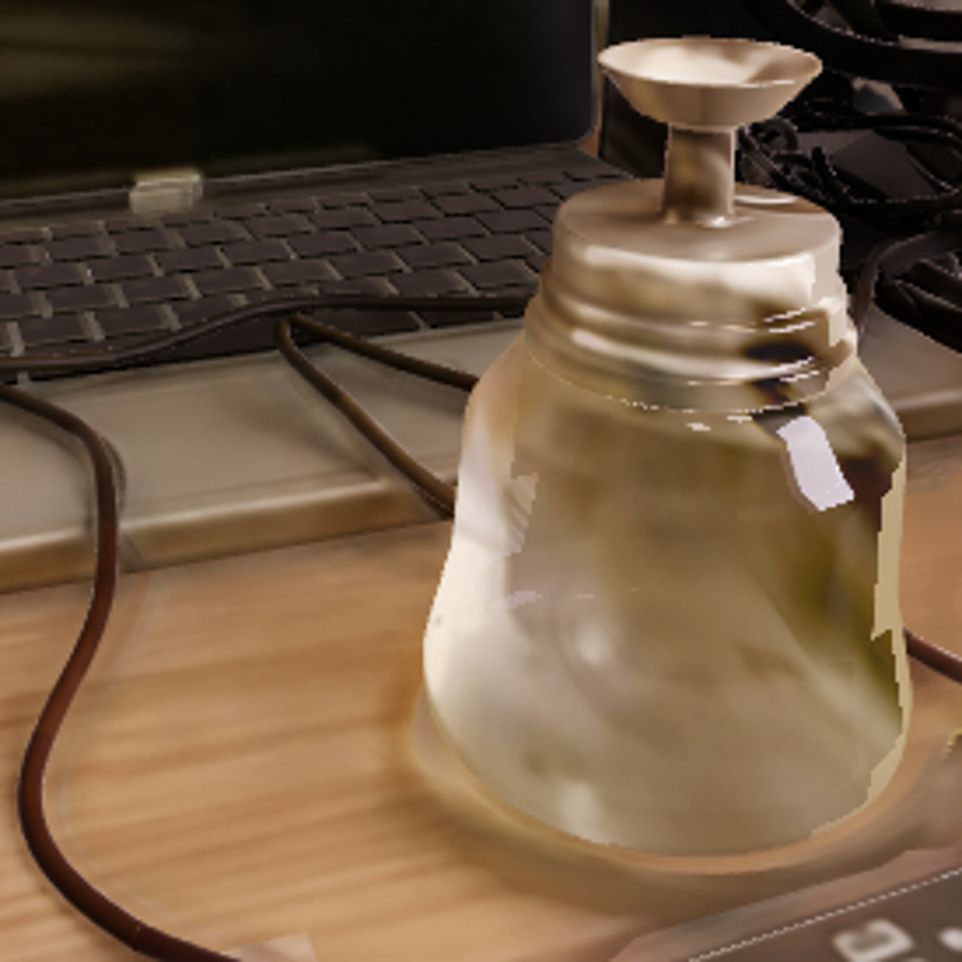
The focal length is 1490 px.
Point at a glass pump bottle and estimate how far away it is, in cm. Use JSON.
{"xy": [764, 596], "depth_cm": 18.6}
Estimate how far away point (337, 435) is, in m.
0.300
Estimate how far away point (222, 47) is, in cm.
43.9
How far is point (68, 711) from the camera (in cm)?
24.0
